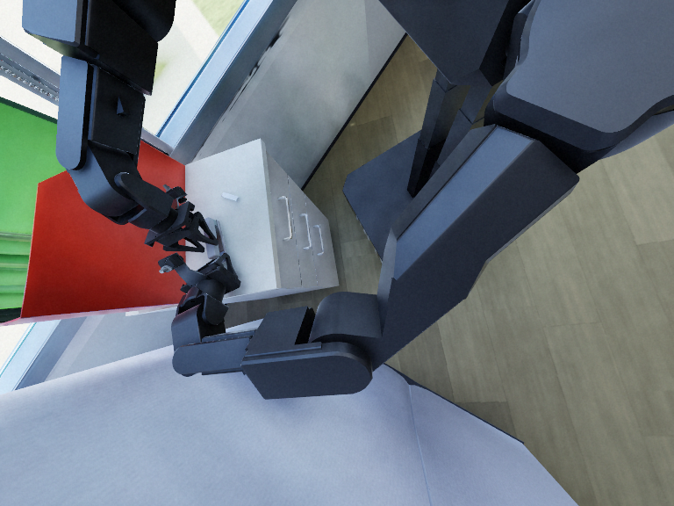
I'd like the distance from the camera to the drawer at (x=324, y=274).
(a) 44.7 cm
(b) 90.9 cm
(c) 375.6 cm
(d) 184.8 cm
(b) 90.9 cm
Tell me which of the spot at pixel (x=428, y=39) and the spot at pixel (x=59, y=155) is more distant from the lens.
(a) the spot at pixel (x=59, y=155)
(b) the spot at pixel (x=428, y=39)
(a) the spot at pixel (x=59, y=155)
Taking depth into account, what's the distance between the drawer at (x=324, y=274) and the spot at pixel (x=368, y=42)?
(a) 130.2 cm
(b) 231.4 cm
(a) 130.2 cm
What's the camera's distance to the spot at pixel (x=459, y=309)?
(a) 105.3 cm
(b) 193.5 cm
(a) 105.3 cm
